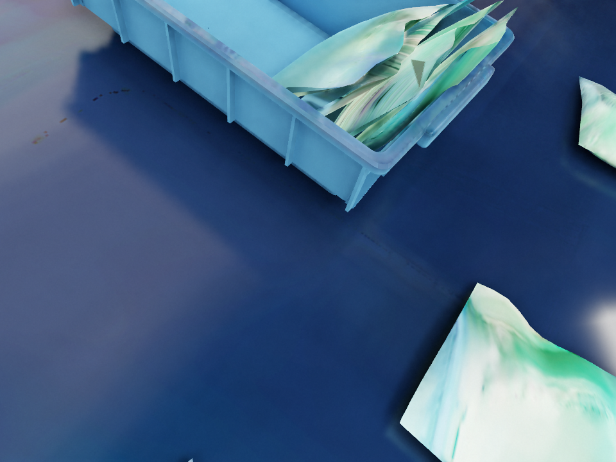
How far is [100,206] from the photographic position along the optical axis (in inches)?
7.73

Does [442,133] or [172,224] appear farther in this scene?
[442,133]

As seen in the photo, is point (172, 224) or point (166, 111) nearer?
point (172, 224)

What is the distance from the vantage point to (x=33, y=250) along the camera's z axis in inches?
7.18

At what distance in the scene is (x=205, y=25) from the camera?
0.25 metres

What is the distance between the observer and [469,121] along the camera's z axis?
263 mm

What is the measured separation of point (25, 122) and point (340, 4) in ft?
0.45

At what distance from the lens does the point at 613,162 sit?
25.9cm

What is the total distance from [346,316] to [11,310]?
103 millimetres

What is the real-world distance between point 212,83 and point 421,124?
0.07 metres

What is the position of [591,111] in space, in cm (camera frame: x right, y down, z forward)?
(12.6, -5.3, 27.0)

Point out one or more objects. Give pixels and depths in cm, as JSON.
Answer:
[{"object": "marbled green sheets", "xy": [344, 51], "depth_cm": 20.5}]

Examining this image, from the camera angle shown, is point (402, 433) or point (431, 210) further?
point (431, 210)

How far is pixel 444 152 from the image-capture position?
0.816ft

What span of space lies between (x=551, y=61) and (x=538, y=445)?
0.663ft

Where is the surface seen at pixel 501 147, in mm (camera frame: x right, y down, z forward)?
(83, -36, 258)

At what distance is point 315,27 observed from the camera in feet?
0.88

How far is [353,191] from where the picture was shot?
0.629 ft
